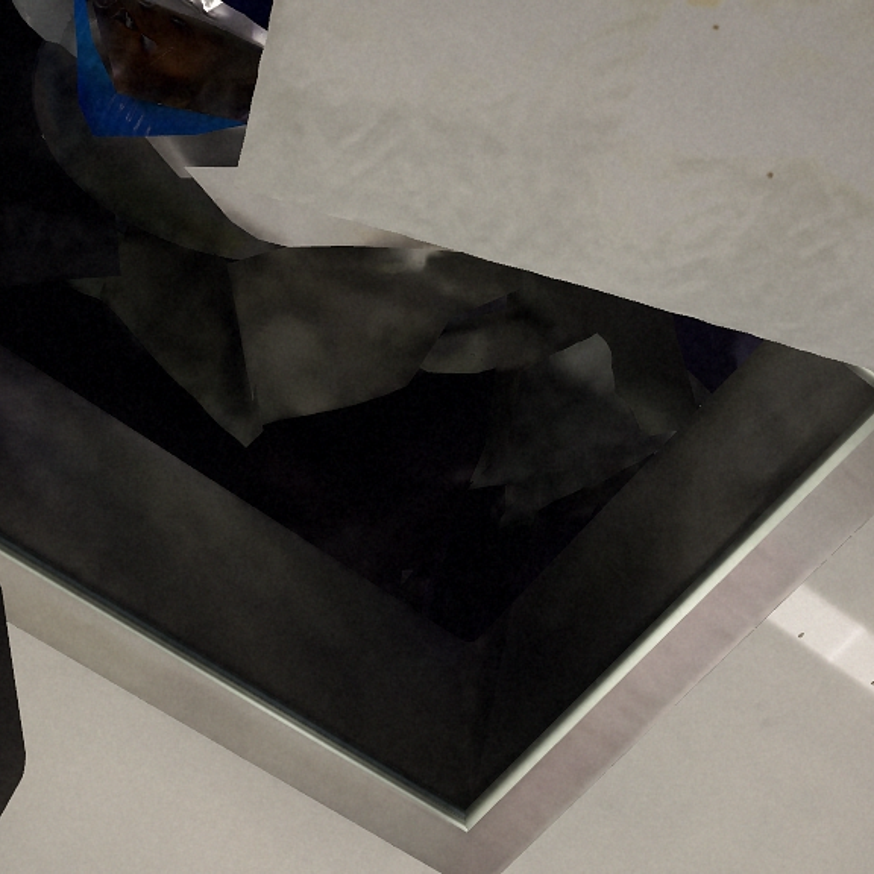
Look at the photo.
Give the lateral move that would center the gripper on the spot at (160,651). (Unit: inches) Approximately 3.3 inches to the left.
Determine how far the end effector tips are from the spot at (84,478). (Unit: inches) I estimate 10.0 inches.
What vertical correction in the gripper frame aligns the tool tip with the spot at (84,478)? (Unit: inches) You'd move 3.1 inches down.
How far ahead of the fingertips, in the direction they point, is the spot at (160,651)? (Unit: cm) Approximately 17.8 centimetres.
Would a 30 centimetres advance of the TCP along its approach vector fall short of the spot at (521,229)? No.
